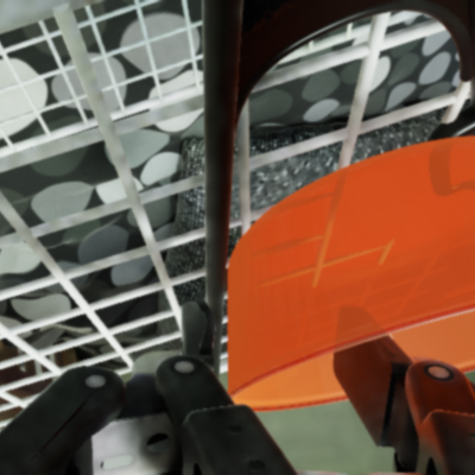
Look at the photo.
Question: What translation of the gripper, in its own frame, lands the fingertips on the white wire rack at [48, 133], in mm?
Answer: left: 111 millimeters, then up: 35 millimeters, then forward: 236 millimeters

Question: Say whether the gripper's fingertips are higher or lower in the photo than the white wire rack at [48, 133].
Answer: lower

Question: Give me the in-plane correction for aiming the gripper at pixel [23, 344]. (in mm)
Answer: left: 79 millimeters, then down: 15 millimeters

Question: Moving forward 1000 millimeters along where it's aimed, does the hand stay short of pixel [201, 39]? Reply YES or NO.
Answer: NO

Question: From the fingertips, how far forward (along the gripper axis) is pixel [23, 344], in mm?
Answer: approx. 22 millimeters

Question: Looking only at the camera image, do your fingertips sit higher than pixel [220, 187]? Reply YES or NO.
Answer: NO

